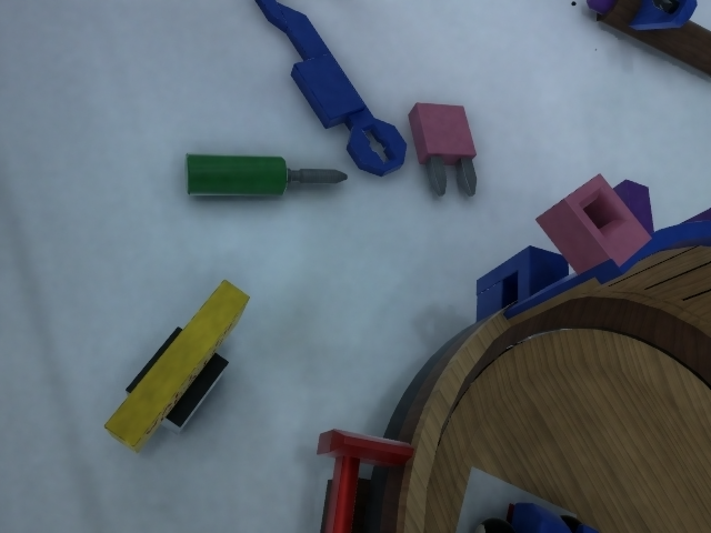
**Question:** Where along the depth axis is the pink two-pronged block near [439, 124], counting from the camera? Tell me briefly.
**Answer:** Looks like 289 mm.

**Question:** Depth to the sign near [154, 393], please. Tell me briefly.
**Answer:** It's about 154 mm away.

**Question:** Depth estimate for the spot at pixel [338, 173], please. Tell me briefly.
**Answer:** The camera is 258 mm from the spot at pixel [338, 173].

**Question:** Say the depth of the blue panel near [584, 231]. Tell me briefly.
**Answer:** About 144 mm from the camera.

